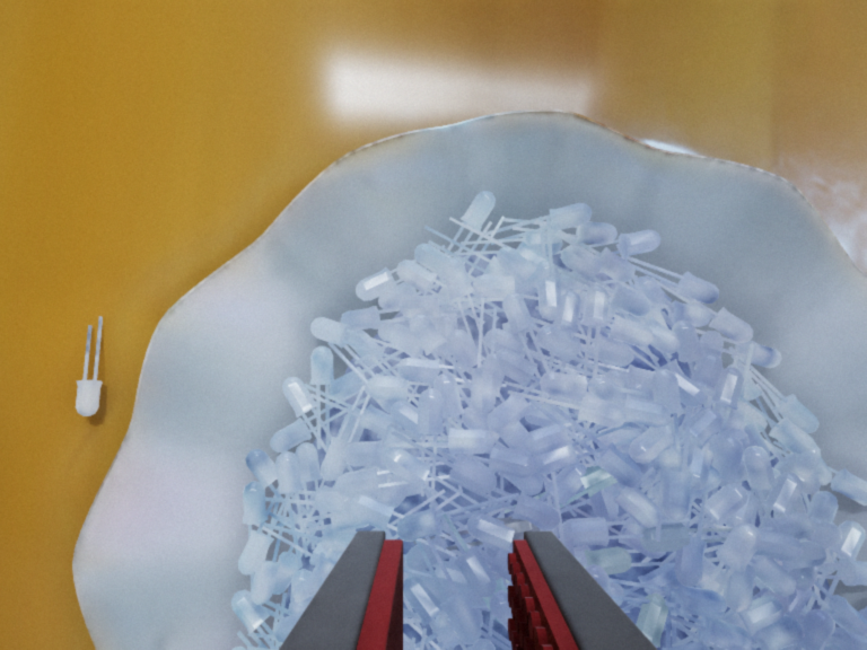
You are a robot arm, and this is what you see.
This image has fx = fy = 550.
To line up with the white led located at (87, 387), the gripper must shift left.
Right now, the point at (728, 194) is 4 inches from the gripper tips.
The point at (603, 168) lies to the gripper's right.
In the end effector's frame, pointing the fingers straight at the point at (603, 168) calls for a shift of 1 inch to the right and 3 inches up.
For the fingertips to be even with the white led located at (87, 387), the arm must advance 2 inches.
